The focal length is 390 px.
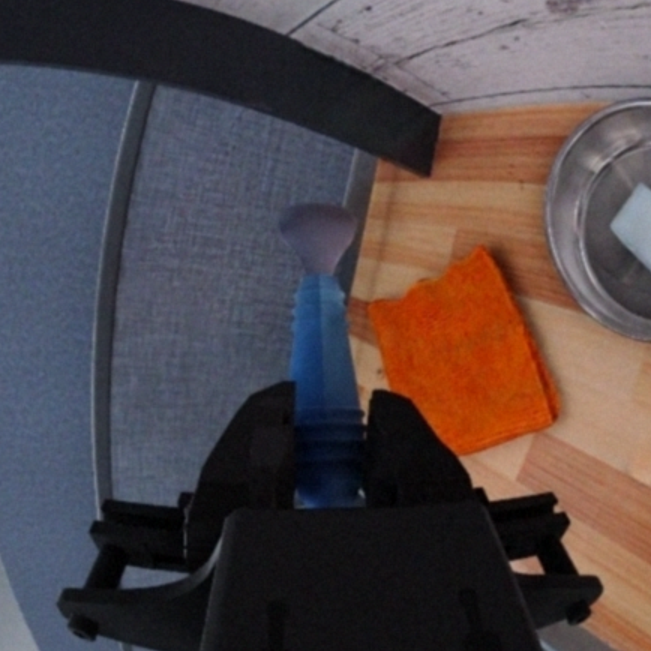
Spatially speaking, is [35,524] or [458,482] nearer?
[458,482]

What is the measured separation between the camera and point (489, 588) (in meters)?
0.027

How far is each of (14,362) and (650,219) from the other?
1.332 feet

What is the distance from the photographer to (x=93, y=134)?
0.793 ft

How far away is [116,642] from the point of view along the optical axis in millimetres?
357

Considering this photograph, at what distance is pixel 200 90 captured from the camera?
154mm

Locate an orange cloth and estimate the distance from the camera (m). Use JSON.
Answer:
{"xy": [432, 341], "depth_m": 0.228}

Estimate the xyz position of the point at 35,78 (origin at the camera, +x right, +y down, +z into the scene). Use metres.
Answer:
(-0.217, -0.193, 0.201)

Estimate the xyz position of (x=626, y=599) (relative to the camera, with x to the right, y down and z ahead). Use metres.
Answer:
(0.142, 0.123, 0.112)

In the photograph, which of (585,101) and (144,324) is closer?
(585,101)

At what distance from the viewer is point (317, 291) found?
0.460ft

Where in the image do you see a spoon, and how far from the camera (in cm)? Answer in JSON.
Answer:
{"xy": [324, 407], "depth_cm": 11.5}

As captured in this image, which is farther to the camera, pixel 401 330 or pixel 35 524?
pixel 35 524

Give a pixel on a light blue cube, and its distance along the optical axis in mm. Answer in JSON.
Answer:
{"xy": [641, 236], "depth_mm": 114}

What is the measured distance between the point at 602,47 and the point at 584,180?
67 millimetres

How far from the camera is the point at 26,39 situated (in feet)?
0.336

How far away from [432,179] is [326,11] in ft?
0.435

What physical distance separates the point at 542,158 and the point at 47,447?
0.425 m

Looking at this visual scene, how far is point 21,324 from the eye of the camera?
0.809 ft

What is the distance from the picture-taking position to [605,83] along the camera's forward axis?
0.127 m
